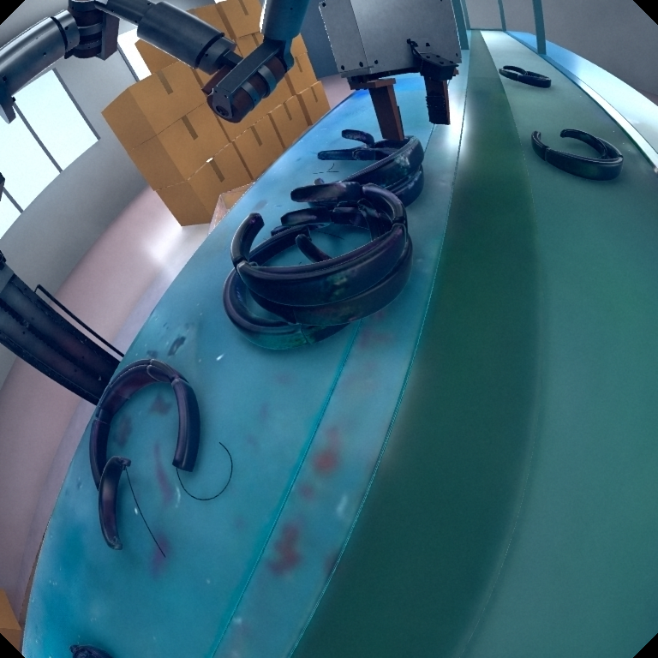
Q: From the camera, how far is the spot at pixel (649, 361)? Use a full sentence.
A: Measured from the camera, the spot at pixel (649, 361) is 16.1 centimeters away.
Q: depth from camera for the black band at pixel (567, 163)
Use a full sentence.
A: The scene depth at the black band at pixel (567, 163) is 29.9 centimeters.
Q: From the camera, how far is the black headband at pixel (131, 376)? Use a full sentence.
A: The photo places the black headband at pixel (131, 376) at a depth of 28.8 centimeters.
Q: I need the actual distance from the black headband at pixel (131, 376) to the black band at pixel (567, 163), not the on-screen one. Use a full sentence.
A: As the crow flies, the black headband at pixel (131, 376) to the black band at pixel (567, 163) is 62.3 centimeters.
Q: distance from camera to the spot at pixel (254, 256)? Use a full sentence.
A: The z-distance from the camera to the spot at pixel (254, 256) is 34.2 centimeters.
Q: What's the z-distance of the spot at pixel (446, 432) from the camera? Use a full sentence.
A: Relative to the camera, the spot at pixel (446, 432) sits at a depth of 19.9 centimeters.
